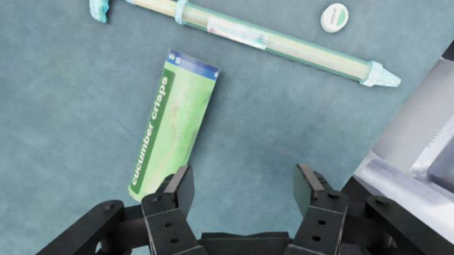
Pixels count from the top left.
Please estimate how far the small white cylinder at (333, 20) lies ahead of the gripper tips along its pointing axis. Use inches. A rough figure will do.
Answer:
Around 8in to go.
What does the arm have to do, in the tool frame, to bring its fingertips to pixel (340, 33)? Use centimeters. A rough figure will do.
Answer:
It's 13cm to the right, 11cm up and 22cm forward.
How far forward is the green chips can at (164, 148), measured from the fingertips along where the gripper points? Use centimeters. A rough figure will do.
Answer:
The green chips can at (164, 148): 16cm.
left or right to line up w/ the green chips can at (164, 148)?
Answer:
My answer: left.
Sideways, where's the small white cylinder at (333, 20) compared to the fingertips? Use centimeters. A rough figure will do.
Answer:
Just about 11cm to the right.
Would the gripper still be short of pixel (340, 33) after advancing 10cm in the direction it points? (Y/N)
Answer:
Y
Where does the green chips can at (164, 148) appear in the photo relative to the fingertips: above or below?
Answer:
In the photo, the green chips can at (164, 148) is above the fingertips.
